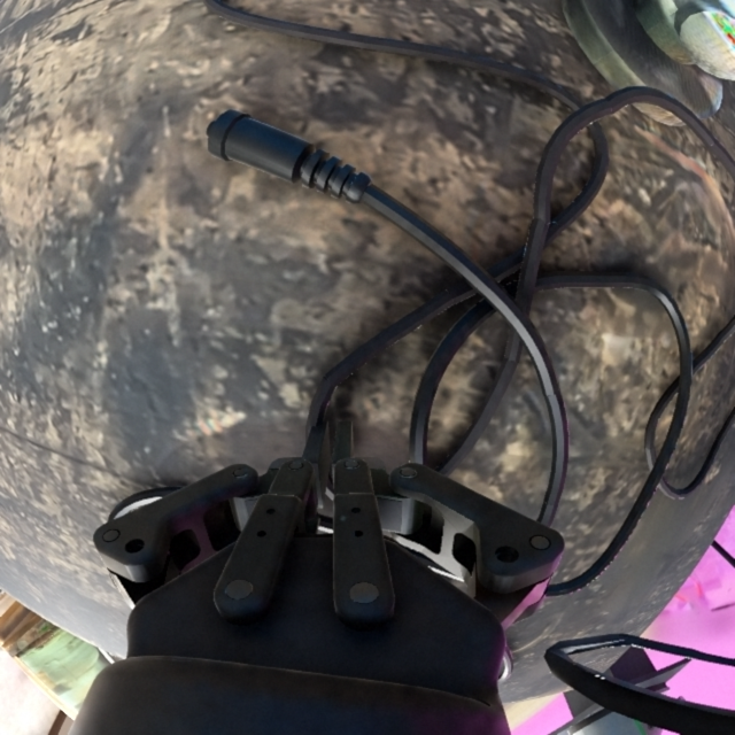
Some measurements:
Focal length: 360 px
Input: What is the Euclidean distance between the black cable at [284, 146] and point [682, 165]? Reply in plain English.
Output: 0.217 metres or so.
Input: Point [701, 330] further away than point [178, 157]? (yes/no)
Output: yes
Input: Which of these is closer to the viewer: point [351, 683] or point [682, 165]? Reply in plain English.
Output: Point [351, 683] is closer to the camera.
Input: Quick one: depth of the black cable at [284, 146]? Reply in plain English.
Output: About 0.111 metres.
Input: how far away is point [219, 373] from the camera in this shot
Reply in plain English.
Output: The camera is 0.157 metres from point [219, 373].
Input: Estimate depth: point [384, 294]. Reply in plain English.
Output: Somewhere near 0.149 metres.
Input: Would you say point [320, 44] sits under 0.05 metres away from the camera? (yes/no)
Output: no
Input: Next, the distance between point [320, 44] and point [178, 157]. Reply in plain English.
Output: roughly 0.084 metres
